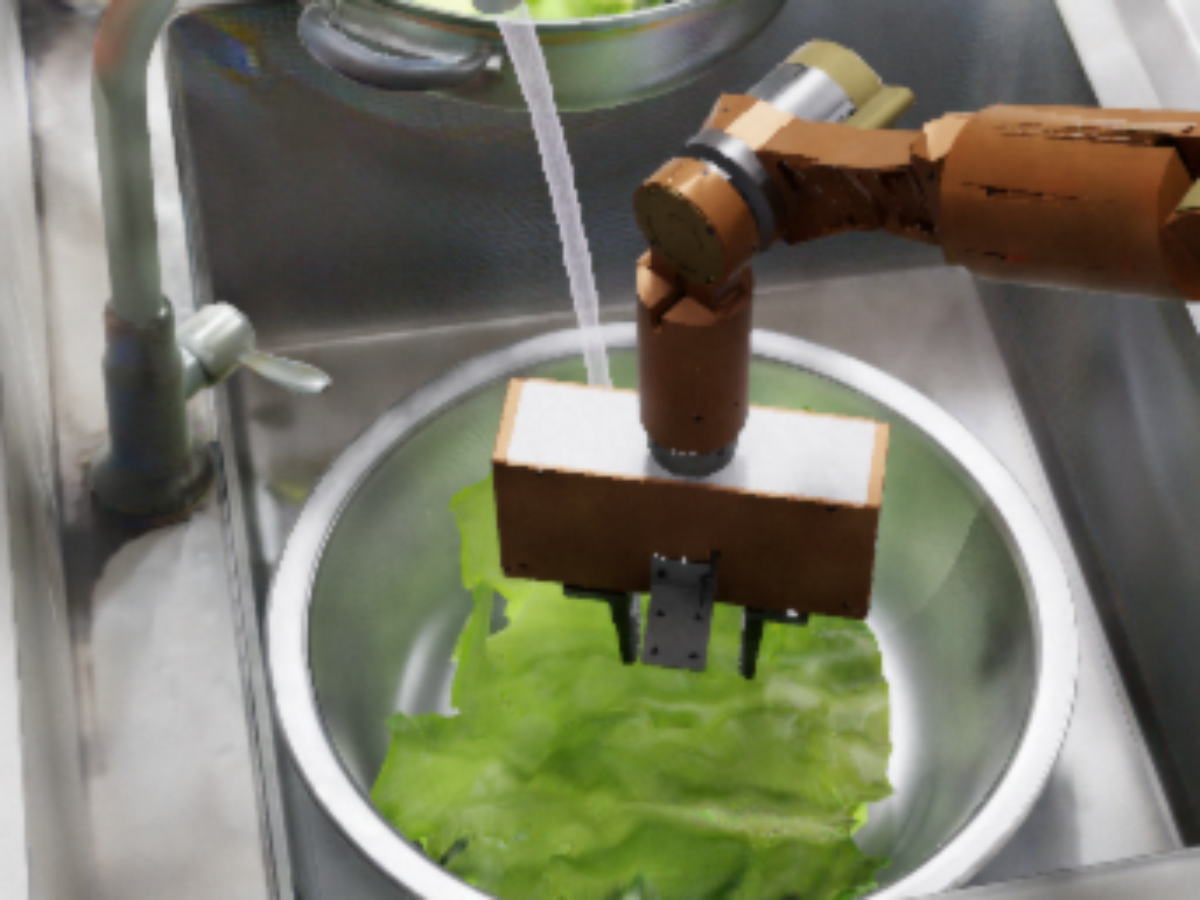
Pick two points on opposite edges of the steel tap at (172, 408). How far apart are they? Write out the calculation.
True size ≈ 7.2 cm
Opposite edges: (165, 514), (178, 326)
Apparent size = √((178 - 165)² + (514 - 326)²) = 188 px
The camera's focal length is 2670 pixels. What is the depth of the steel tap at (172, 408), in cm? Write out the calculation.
Distance from the camera = focal length × true size / apparent size = 2670 × 7.2 / 188 = 102.3 cm
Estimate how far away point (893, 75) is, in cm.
133.9
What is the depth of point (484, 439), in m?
1.272
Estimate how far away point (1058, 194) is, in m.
0.836
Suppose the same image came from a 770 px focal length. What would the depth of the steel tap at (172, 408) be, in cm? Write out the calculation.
Distance from the camera = focal length × true size / apparent size = 770 × 7.2 / 188 = 29.5 cm
